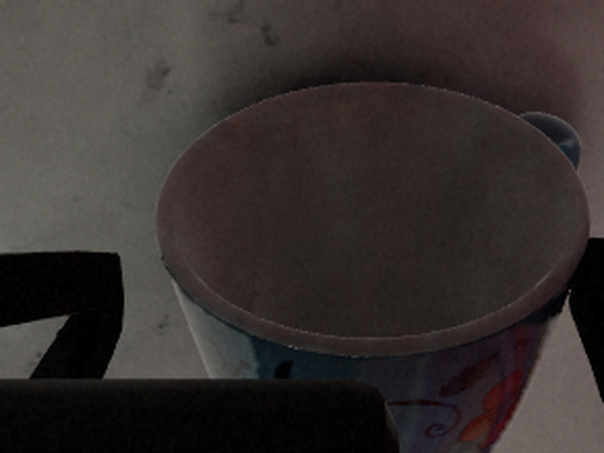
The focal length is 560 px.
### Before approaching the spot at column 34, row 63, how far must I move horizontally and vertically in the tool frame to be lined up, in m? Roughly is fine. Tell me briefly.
Go 0.07 meters to the left and 0.04 meters up.

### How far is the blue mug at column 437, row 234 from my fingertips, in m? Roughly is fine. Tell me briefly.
roughly 0.05 meters

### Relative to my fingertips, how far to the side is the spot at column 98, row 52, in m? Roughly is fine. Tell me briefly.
My estimate is 0.06 meters to the left.

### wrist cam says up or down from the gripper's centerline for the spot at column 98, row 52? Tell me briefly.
Up, in the camera frame.

